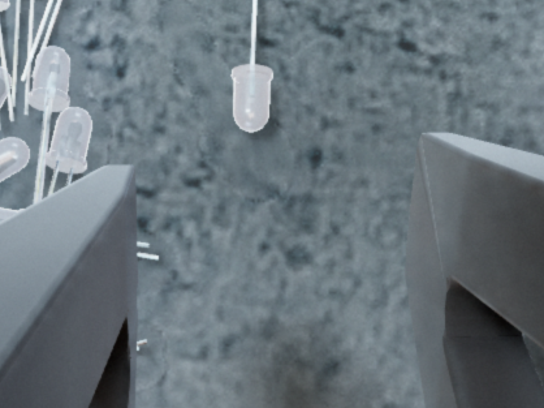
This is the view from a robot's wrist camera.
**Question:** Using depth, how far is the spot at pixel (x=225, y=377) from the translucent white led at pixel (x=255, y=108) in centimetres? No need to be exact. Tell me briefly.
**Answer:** 4 cm

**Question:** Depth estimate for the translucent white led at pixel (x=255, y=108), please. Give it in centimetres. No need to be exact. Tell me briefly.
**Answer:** Estimated at 15 cm.

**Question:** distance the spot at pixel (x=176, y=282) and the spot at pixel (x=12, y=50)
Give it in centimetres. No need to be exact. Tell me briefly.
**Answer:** Roughly 4 cm in a straight line.

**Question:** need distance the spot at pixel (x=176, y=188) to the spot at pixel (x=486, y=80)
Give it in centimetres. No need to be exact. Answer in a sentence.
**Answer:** I'd say 5 cm.

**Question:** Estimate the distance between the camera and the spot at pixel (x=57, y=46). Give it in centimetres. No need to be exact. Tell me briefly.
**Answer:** About 16 cm.

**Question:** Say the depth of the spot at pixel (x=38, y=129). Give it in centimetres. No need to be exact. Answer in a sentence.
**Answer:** I'd estimate 16 cm.

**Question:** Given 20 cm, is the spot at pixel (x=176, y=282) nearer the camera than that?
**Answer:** Yes

